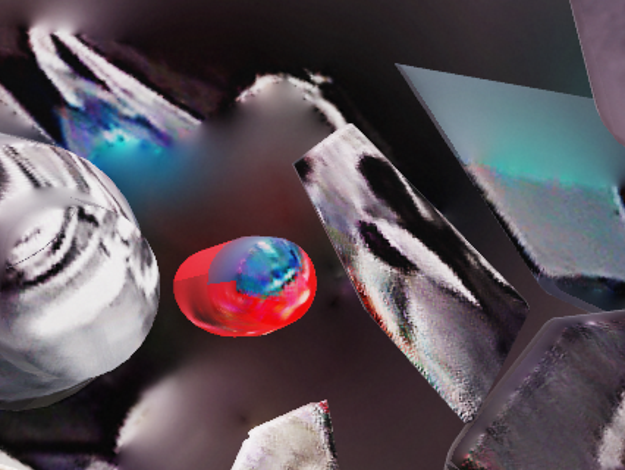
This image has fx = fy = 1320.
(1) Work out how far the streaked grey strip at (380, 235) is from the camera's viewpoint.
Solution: Approximately 66.6cm.
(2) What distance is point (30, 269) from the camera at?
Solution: Approximately 61.5cm.
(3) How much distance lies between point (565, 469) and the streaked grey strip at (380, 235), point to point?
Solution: Approximately 15.7cm.
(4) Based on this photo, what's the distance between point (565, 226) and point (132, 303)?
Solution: Approximately 21.5cm.
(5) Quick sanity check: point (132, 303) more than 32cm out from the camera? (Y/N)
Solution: Y.
